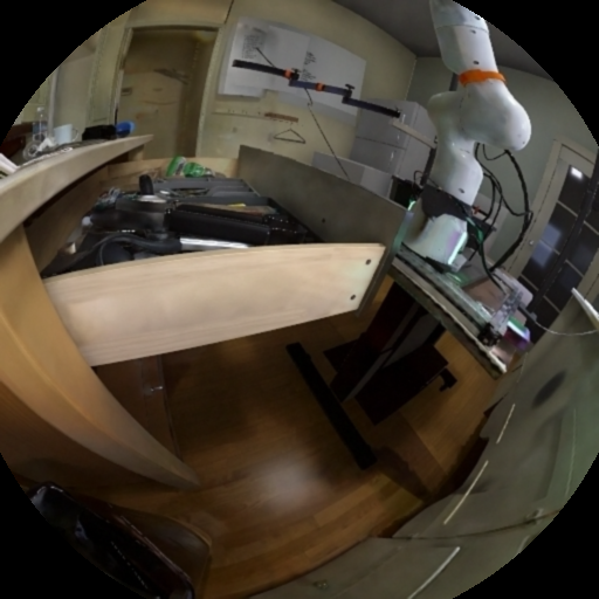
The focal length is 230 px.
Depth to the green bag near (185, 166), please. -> 59.7 centimetres.
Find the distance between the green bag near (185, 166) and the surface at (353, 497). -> 131.8 centimetres.
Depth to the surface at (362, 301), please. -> 36.3 centimetres.
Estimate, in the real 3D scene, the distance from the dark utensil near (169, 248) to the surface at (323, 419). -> 91.5 centimetres.
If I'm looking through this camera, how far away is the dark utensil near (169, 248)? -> 24.3 centimetres.
